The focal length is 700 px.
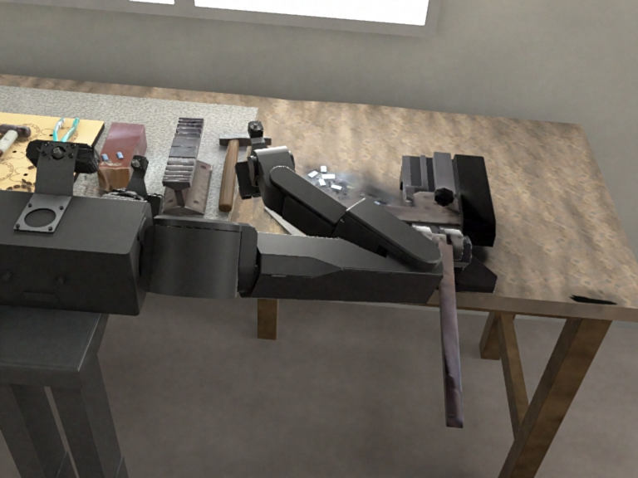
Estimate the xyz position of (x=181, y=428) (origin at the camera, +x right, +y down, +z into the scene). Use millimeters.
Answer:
(-445, 615, 2265)

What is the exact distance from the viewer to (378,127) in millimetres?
1916

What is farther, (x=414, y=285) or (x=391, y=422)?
(x=391, y=422)

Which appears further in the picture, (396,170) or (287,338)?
(287,338)

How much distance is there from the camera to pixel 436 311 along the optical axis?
107.05 inches

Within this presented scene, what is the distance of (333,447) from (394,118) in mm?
1062

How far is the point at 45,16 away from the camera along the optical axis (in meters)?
2.02

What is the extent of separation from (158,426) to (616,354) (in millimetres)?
1676

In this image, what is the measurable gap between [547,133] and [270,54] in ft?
2.70

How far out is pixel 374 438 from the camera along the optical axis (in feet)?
7.48

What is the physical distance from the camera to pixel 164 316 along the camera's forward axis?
262.0 cm

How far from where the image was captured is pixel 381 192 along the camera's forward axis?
1696mm

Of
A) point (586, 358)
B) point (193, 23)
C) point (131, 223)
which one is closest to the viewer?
point (131, 223)

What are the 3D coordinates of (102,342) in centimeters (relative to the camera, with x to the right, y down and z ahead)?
(-77.7, 37.2, 251.2)

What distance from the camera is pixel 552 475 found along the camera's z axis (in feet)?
7.26

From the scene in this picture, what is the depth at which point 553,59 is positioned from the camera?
6.568ft

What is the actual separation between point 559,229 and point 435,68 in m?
0.67
